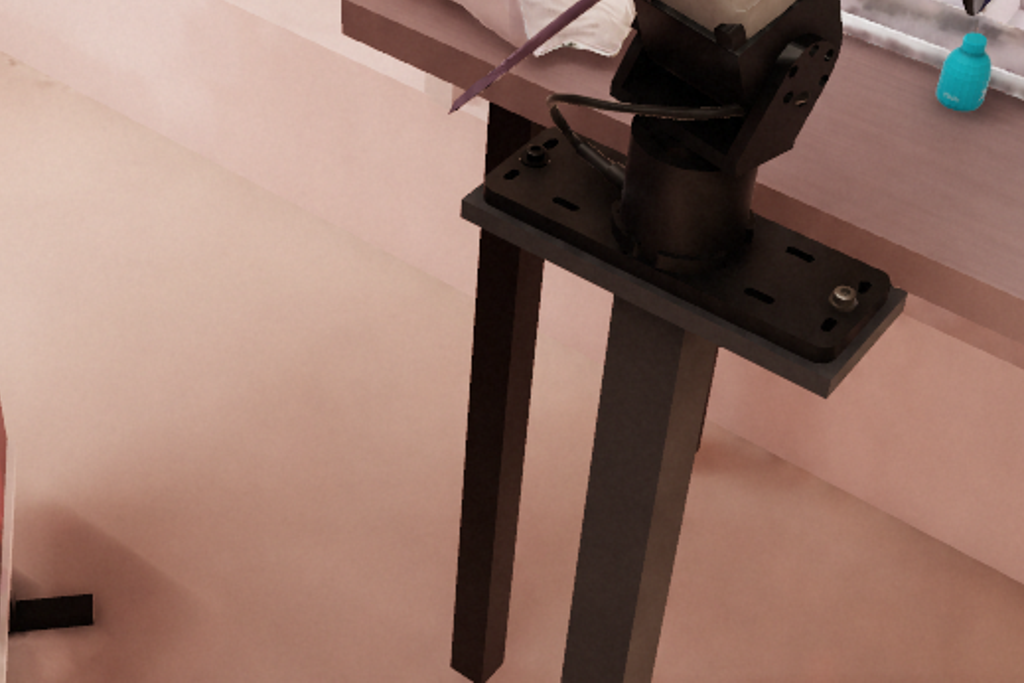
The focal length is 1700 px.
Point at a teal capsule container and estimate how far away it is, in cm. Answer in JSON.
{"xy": [953, 85], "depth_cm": 95.7}
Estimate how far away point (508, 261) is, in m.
1.222
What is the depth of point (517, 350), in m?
1.281
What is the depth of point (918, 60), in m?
1.003
